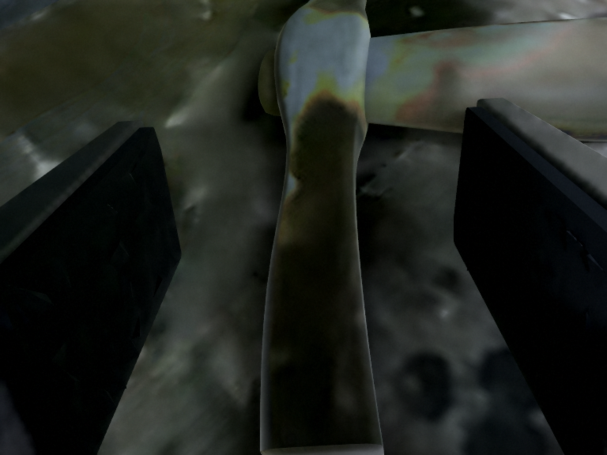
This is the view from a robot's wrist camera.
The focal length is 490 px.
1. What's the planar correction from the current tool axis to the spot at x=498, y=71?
You'd go 3.8 cm right and 1.3 cm up.
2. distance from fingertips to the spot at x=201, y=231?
Estimated at 4.1 cm.
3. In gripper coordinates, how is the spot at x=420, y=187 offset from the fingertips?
Shift 2.6 cm right, 1.4 cm down and 3.2 cm forward.
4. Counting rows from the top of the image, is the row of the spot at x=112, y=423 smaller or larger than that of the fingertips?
The row number is larger for the spot at x=112, y=423.
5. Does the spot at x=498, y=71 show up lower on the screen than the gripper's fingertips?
No.
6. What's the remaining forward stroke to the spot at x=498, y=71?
About 3.0 cm along the axis.
